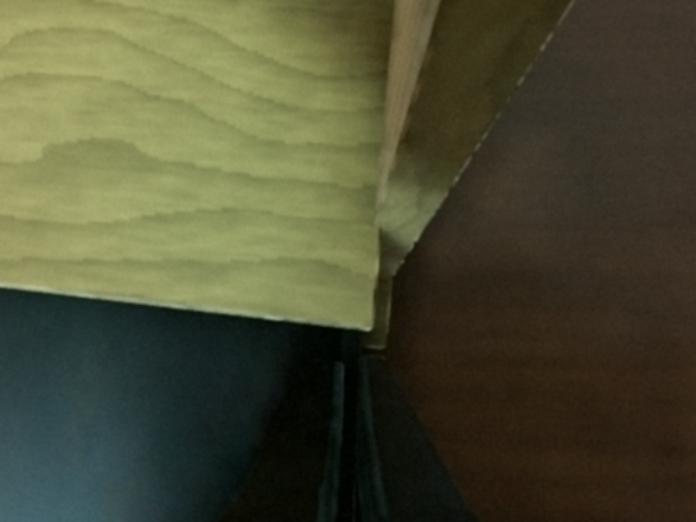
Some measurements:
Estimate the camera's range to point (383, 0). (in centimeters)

Roughly 8.2 cm

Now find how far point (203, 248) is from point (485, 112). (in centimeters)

Roughly 4.4 cm

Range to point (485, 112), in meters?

Roughly 0.041 m

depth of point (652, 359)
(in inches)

Roughly 5.0 in

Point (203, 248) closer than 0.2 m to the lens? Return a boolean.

True

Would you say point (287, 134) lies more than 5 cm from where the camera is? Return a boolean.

True

